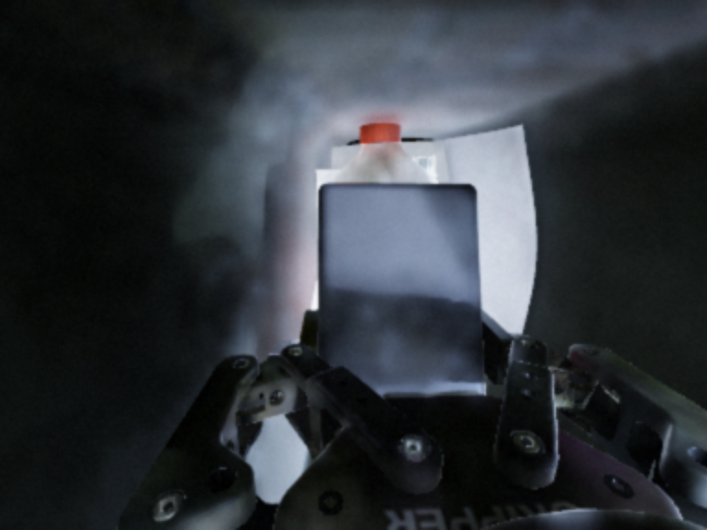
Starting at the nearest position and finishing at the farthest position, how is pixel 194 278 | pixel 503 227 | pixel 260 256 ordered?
pixel 194 278 → pixel 260 256 → pixel 503 227

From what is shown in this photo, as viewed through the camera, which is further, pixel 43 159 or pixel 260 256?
pixel 260 256

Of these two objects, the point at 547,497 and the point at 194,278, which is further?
the point at 194,278

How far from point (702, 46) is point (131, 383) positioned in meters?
0.217

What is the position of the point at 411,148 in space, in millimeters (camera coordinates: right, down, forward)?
(72, -145, 382)

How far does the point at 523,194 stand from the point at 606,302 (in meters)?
0.105

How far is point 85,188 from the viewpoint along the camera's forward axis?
0.069m

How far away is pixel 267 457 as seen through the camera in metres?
0.198

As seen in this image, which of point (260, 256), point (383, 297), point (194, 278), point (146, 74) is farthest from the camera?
point (260, 256)

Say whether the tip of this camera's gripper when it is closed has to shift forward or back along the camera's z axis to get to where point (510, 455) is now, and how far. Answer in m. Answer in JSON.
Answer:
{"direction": "back", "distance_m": 0.104}

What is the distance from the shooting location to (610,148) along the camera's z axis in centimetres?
18.4

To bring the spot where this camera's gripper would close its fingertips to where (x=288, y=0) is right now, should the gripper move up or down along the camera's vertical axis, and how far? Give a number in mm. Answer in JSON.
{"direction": "up", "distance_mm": 103}

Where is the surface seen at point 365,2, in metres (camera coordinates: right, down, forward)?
(0.004, -0.079, 0.092)

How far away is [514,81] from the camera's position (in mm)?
166

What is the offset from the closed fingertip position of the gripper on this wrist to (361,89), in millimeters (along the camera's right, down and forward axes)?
(-15, -131, 10)

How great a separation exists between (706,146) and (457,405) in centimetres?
16.2

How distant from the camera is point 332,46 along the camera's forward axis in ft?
0.390

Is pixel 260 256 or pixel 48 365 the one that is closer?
pixel 48 365

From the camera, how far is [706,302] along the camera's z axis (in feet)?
0.499

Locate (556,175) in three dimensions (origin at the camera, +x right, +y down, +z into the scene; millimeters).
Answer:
(156, -68, 237)

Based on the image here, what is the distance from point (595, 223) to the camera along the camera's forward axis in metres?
0.210

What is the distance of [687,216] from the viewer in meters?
0.152

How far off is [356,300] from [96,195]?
0.308 ft

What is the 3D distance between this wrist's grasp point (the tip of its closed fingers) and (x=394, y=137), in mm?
188

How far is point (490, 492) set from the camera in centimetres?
6.5

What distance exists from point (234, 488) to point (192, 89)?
11.2 centimetres

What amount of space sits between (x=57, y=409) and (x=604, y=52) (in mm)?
209
